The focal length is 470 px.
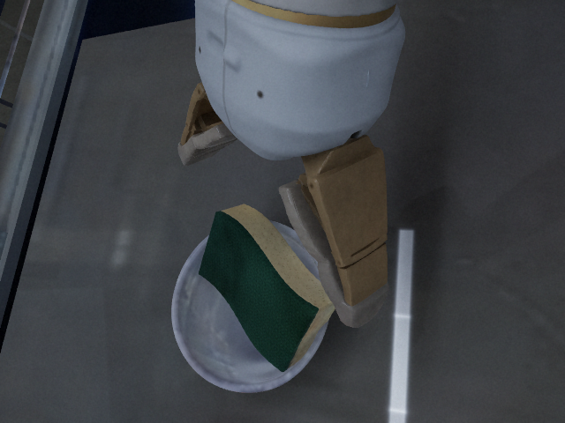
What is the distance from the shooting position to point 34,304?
1.667 feet

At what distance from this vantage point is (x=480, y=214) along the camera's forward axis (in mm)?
376

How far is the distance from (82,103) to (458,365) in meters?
0.510

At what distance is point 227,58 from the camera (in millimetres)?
189

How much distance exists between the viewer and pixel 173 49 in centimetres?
55.5

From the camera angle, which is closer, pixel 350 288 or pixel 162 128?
pixel 350 288

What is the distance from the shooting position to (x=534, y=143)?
37.9 cm

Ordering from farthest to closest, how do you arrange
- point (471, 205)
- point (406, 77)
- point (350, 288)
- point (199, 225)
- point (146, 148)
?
point (146, 148)
point (199, 225)
point (406, 77)
point (471, 205)
point (350, 288)

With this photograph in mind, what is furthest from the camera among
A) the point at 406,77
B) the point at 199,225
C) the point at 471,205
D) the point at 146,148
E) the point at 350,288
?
the point at 146,148

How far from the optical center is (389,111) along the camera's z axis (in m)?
0.432

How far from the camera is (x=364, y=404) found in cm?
36.3

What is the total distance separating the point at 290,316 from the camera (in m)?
0.308

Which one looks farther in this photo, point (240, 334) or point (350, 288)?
point (240, 334)

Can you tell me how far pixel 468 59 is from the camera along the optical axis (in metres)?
0.421

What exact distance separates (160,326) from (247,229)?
0.178 m

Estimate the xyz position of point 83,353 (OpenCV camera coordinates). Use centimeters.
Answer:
(-19.9, 14.2, 46.7)

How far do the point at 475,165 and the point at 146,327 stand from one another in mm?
335

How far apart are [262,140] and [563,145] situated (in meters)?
0.285

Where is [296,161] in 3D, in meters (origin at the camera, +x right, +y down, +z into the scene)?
(0.013, -0.048, 0.450)

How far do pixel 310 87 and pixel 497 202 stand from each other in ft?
0.843

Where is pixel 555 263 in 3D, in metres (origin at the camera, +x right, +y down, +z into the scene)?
(0.203, 0.039, 0.347)

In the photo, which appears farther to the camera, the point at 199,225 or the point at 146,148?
the point at 146,148

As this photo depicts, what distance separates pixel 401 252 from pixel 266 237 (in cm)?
12.6
